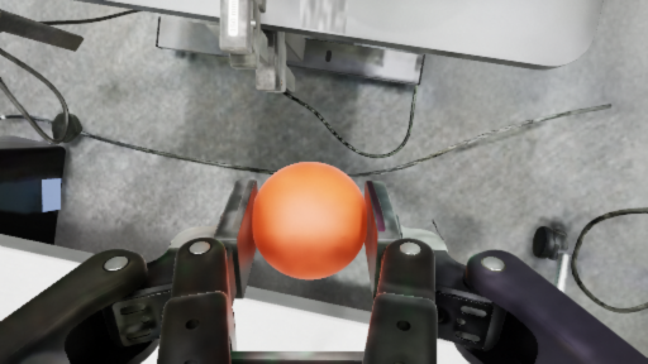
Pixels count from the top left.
### How far back from the lens is the red ball located at column 305, row 231? I need it in centimeters.
about 12.5 centimeters

### Tell which is farther away: the point at column 300, row 194 or the point at column 34, row 341.
the point at column 300, row 194

### Which object lies further away from the lens, the point at column 198, row 315 or the point at column 295, row 216?
the point at column 295, row 216

